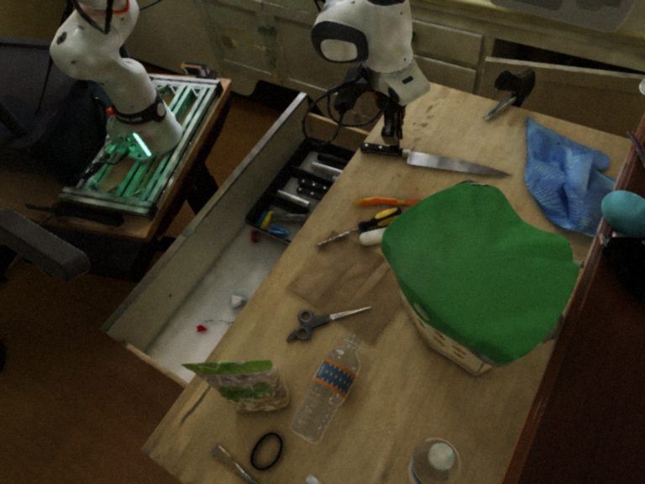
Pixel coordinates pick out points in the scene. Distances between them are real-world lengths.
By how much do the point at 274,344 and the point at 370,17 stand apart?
1.969 feet

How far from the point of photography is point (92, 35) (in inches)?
39.14

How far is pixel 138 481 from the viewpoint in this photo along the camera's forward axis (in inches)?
64.67

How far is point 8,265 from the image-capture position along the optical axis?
2.104 meters

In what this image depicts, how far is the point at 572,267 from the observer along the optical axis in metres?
0.653

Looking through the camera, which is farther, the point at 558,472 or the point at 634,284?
the point at 634,284

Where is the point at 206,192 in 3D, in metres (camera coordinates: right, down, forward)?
(-0.368, -0.156, 1.503)

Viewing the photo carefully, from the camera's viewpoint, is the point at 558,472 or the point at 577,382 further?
the point at 577,382

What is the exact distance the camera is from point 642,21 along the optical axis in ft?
4.121

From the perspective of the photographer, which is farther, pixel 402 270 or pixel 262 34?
pixel 262 34

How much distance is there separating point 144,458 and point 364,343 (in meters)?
1.219

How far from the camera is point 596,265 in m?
0.727

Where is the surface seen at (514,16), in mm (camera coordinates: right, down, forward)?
(544, -640, 1346)

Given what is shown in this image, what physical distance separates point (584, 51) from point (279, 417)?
1.286 meters

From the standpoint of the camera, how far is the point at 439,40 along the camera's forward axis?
61.25 inches

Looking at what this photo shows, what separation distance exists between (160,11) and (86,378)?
167.8 cm

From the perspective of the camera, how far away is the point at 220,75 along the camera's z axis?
2.395m
